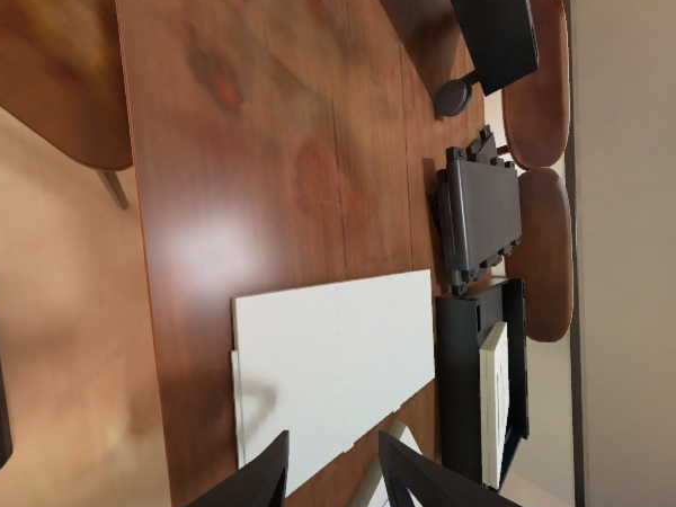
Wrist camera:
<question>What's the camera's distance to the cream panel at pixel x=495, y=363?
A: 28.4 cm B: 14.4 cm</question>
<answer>A</answer>
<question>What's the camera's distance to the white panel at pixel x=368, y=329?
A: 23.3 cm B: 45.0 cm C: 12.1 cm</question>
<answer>A</answer>
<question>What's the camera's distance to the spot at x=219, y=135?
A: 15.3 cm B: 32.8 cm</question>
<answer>A</answer>
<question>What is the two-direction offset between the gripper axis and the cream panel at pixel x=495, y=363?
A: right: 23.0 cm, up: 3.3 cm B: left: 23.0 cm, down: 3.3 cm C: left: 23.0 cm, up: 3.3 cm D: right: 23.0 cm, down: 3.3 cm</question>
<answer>D</answer>
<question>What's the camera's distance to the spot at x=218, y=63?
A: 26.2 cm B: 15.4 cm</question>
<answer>B</answer>
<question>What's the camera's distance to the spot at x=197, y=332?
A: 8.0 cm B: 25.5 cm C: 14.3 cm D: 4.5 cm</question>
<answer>C</answer>
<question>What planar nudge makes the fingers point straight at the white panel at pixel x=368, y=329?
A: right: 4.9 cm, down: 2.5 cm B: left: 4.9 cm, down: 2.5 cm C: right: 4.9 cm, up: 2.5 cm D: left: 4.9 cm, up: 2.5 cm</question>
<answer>C</answer>
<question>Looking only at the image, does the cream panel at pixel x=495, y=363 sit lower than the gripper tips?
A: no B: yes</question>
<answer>A</answer>
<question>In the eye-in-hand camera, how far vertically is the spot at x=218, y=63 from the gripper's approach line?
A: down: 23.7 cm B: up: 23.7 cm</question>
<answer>B</answer>
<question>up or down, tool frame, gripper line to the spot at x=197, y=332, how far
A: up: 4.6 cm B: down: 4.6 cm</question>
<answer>A</answer>
